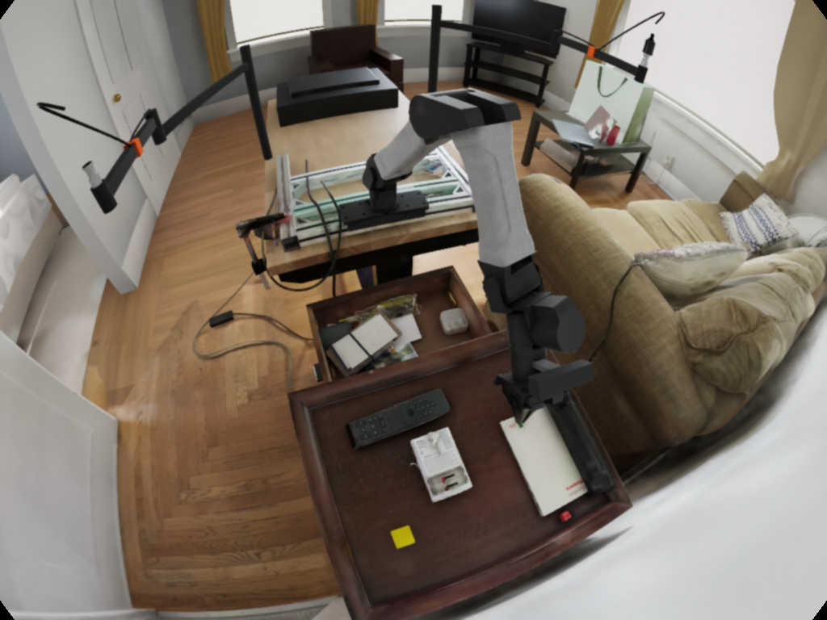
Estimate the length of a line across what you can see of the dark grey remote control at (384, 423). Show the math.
True size ≈ 18.1 cm
Edge pixels: (349, 437), (446, 399)
Size in pixels = √((446 - 349)² + (437 - 399)²) = 104 px
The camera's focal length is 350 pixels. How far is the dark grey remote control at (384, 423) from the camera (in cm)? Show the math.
Depth = focal length · true size / size in pixels = 350 · 18.1 / 104 = 60.9 cm
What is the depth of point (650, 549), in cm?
30.8
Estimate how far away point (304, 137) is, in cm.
109.1
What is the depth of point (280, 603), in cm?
82.1
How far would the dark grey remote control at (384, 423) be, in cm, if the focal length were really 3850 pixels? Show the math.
Depth = focal length · true size / size in pixels = 3850 · 18.1 / 104 = 670.0 cm
